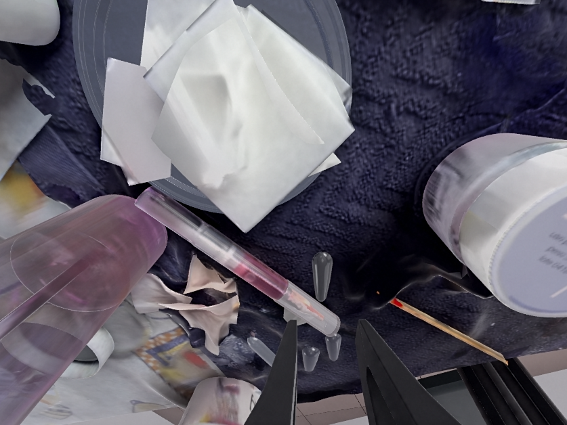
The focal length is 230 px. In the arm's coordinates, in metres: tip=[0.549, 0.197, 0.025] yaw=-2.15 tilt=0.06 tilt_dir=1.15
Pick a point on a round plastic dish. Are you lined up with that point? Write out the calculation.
Round plastic dish: pixel (93, 15)
Going straight down, the gripper lands at: (322, 275)
Offset right in the image: about -0.082 m
Offset up in the image: about 0.111 m
Image right, in the arm's axes = (cos(yaw), sin(yaw)) = (cos(-2.15), sin(-2.15)) = (-0.547, -0.837)
Image up, in the arm's axes = (-sin(yaw), cos(yaw)) = (0.837, -0.547)
Move = offset right * image right + offset up * image up = -0.082 * (-0.547, -0.837) + 0.111 * (0.837, -0.547) = (0.138, 0.008) m
Target = tip + move = (0.549, 0.197) + (0.138, 0.008) = (0.687, 0.205) m
Distance to move = sqrt(0.138^2 + 0.008^2) = 0.138 m
Lined up (within 0.02 m)? 0.138 >= 0.02, so no
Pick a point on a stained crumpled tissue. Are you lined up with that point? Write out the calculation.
Stained crumpled tissue: pixel (148, 293)
Going straight down, the gripper lands at: (322, 275)
Offset right in the image: about -0.095 m
Offset up in the image: about -0.011 m
Image right, in the arm's axes = (cos(yaw), sin(yaw)) = (cos(-2.15), sin(-2.15)) = (-0.547, -0.837)
Image up, in the arm's axes = (-sin(yaw), cos(yaw)) = (0.837, -0.547)
Move = offset right * image right + offset up * image up = -0.095 * (-0.547, -0.837) + (-0.011) * (0.837, -0.547) = (0.043, 0.086) m
Target = tip + move = (0.549, 0.197) + (0.043, 0.086) = (0.592, 0.283) m
Distance to move = sqrt(0.043^2 + 0.086^2) = 0.096 m
Lined up (within 0.02 m)? 0.096 >= 0.02, so no
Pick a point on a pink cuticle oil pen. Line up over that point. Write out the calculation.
Pink cuticle oil pen: pixel (234, 262)
Going straight down, the gripper lands at: (322, 275)
Offset right in the image: about -0.044 m
Offset up in the image: about 0.014 m
Image right, in the arm's axes = (cos(yaw), sin(yaw)) = (cos(-2.15), sin(-2.15)) = (-0.547, -0.837)
Image up, in the arm's axes = (-sin(yaw), cos(yaw)) = (0.837, -0.547)
Move = offset right * image right + offset up * image up = -0.044 * (-0.547, -0.837) + 0.014 * (0.837, -0.547) = (0.036, 0.029) m
Target = tip + move = (0.549, 0.197) + (0.036, 0.029) = (0.585, 0.226) m
Distance to move = sqrt(0.036^2 + 0.029^2) = 0.046 m
Lined up to begin with (within 0.02 m)? 0.046 >= 0.02, so no
